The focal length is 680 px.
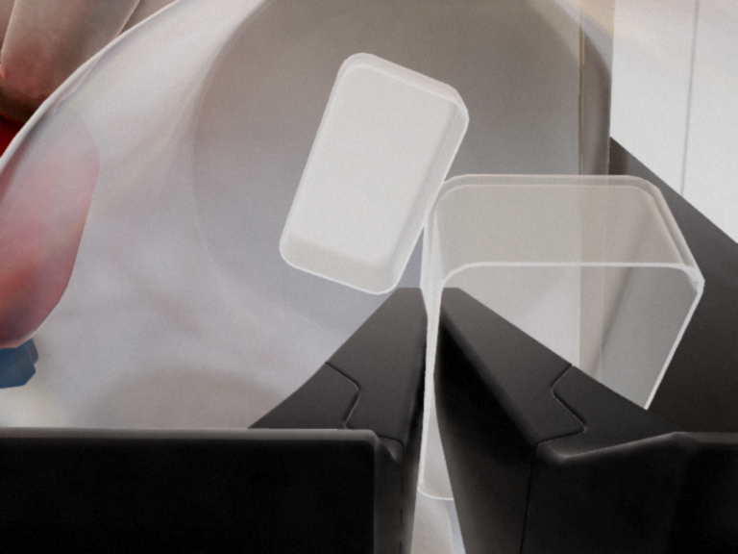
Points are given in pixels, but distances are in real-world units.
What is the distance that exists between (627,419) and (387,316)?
3.7 centimetres

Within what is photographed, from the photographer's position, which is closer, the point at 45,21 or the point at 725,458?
the point at 725,458

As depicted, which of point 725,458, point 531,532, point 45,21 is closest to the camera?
point 725,458

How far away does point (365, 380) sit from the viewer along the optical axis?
0.07 meters

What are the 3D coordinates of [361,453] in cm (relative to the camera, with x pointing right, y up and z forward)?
(0.0, -0.9, 3.6)

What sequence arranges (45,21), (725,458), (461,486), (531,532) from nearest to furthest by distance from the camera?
(725,458) → (531,532) → (461,486) → (45,21)

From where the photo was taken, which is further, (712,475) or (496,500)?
(496,500)

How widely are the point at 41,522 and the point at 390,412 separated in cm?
3.4

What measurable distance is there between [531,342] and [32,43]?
0.12 metres

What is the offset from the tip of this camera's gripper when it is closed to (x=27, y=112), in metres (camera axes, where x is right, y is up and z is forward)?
(-0.083, 0.043, 0.037)

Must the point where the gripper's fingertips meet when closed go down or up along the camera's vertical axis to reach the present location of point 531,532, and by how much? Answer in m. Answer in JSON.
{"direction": "down", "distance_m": 0.016}

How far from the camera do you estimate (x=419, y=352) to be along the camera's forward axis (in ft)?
0.27

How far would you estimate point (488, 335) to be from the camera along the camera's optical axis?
3.38 inches

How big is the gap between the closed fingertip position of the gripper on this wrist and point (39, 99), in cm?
9.9

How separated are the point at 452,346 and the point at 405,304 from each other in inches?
0.46

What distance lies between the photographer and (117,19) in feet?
0.47

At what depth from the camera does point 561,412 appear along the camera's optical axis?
0.214ft

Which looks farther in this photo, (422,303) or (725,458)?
(422,303)

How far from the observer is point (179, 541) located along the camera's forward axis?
1.53 inches

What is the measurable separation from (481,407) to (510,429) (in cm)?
1.0

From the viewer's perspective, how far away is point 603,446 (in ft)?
0.19

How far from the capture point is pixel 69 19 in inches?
5.43

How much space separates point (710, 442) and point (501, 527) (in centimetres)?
4.0

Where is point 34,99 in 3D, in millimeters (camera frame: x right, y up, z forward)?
(-73, 38, 148)

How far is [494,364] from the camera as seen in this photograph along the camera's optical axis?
77 mm

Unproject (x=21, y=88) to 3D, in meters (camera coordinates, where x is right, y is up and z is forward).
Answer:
(-0.074, 0.040, 0.145)

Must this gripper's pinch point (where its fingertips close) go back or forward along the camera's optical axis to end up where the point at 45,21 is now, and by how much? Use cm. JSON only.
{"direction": "forward", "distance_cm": 2.6}
